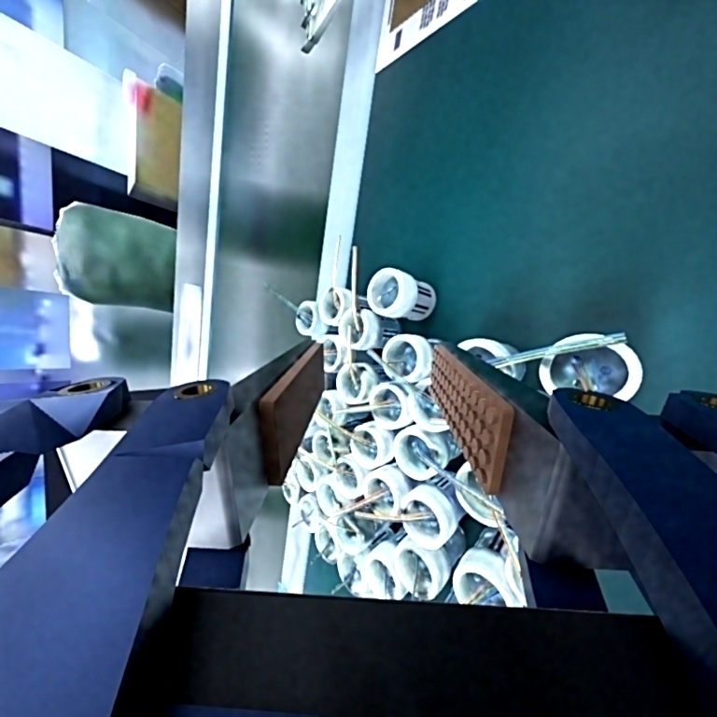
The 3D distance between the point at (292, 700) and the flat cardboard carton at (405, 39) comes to 40 cm.
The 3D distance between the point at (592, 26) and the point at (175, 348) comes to 109 cm.
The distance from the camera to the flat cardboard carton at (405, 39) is 24 cm.
